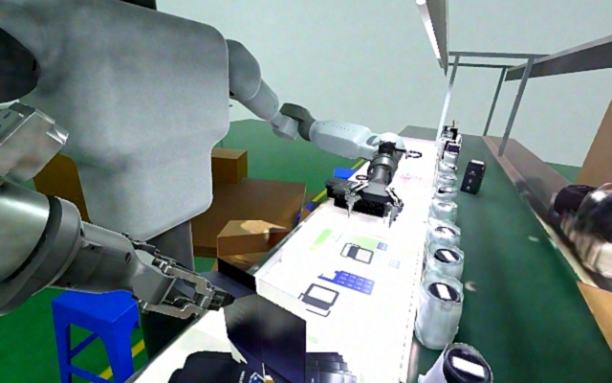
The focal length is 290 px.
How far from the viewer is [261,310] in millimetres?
381

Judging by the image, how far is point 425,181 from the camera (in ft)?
5.297

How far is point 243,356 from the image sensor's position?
18.17 inches

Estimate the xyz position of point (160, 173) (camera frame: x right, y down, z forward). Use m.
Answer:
(-0.257, -0.031, 0.506)

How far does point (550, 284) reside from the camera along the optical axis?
84.4 cm

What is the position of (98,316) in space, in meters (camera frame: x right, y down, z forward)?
(-0.727, 0.438, 1.008)

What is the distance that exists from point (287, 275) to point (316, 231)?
261 millimetres

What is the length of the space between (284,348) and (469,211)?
1222 millimetres

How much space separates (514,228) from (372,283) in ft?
2.653

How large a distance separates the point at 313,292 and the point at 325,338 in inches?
5.34

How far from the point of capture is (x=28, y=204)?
0.177 metres

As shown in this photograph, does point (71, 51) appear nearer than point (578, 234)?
Yes

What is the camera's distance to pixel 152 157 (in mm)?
476

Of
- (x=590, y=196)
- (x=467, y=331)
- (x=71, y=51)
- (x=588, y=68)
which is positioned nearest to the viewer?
(x=71, y=51)

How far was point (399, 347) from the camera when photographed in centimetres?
58.2

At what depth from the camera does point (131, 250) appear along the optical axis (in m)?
0.236

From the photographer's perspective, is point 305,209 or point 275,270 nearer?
point 275,270
